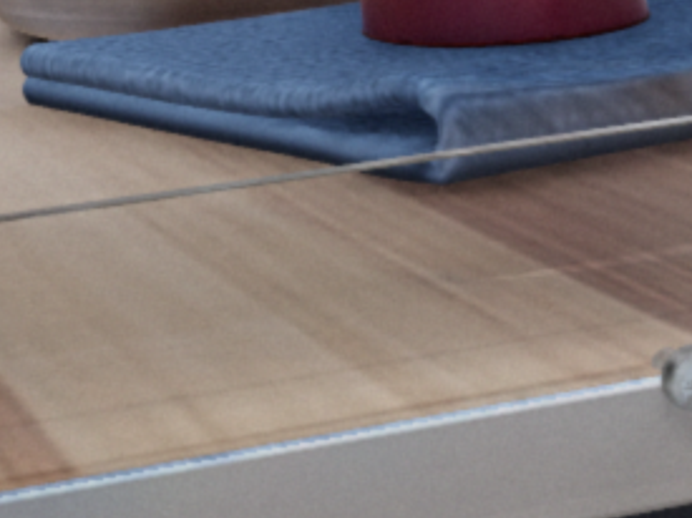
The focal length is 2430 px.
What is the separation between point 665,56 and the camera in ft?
1.04

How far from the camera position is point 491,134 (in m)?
0.29

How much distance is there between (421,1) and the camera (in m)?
0.34

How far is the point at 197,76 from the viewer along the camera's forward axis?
33.0 cm

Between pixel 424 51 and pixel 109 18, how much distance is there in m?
0.09

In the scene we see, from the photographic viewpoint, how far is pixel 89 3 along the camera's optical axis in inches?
16.03

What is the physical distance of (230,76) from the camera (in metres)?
0.33

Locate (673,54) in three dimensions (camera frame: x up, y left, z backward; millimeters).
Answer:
(27, -43, -320)

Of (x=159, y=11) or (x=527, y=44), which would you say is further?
(x=159, y=11)

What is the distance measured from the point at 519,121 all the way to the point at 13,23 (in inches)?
6.26

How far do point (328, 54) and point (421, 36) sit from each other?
1.4cm

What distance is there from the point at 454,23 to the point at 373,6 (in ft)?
0.05

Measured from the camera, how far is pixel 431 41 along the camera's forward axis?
0.34 meters

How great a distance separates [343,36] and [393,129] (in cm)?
5.2

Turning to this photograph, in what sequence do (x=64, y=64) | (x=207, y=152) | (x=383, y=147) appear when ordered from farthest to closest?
(x=64, y=64)
(x=207, y=152)
(x=383, y=147)

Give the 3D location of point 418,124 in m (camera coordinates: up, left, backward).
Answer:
(0.017, -0.009, -0.308)

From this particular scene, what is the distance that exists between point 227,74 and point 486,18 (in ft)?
0.12

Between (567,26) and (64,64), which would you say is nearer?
(567,26)

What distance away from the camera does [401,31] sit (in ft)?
1.11

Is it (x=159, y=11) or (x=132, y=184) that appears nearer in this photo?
(x=132, y=184)

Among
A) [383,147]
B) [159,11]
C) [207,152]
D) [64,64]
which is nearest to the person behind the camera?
[383,147]

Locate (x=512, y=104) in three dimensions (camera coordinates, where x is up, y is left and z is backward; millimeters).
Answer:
(19, -20, -292)

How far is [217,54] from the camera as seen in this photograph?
34.7 centimetres
